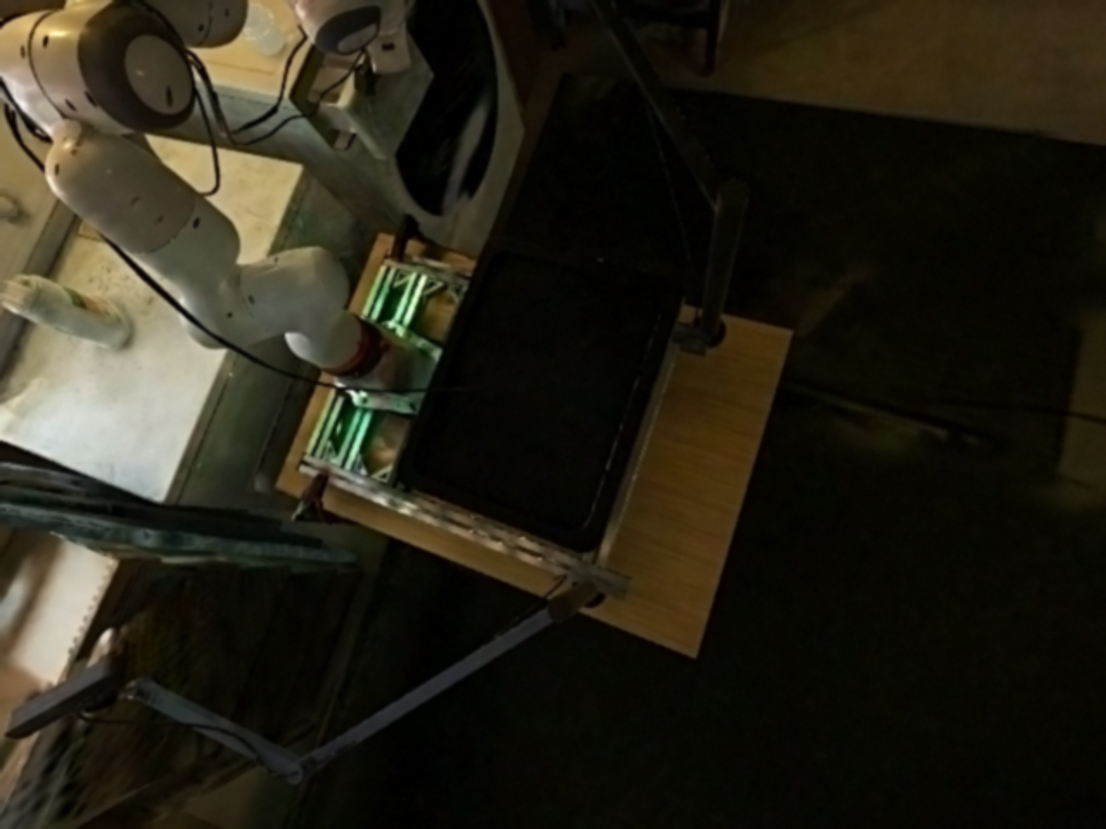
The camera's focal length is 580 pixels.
- Could a parallel gripper set to 200 mm close around the black rectangular panel at (560, 423)? (Y/N)
= N.
- How much is the distance from the black rectangular panel at (560, 423) to the white laundry bottle at (64, 308)? Give it in mm.
= 958
